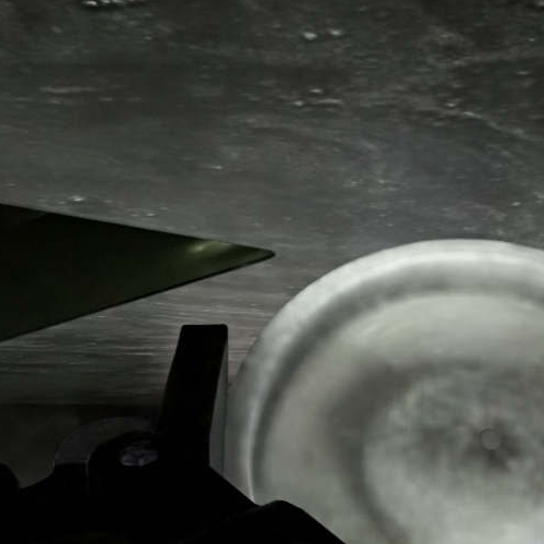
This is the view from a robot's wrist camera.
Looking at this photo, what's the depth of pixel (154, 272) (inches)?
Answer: 15.7 inches
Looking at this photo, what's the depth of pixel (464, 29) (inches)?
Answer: 7.3 inches
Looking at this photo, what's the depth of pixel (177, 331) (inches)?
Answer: 19.2 inches
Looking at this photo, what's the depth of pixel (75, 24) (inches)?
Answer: 6.9 inches
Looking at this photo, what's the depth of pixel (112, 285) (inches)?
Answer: 16.5 inches
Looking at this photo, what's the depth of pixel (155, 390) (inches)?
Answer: 28.4 inches
